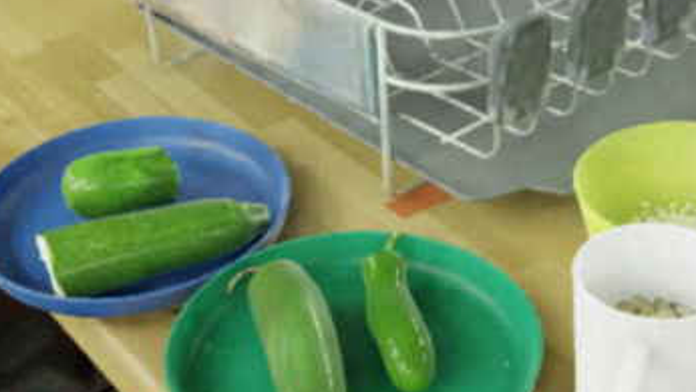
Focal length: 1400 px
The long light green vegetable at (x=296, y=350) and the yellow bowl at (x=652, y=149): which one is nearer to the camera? the long light green vegetable
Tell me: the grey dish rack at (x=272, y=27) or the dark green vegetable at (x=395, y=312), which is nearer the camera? the dark green vegetable
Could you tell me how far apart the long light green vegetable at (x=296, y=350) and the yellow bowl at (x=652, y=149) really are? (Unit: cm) 25.8cm
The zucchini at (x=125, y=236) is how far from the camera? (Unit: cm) 74.9cm
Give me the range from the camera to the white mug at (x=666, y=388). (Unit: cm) 61.7cm
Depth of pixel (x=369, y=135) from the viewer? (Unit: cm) 84.0cm
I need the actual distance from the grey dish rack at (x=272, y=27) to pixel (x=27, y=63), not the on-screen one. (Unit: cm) 25.4cm
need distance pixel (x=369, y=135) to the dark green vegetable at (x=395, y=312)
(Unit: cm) 17.4cm
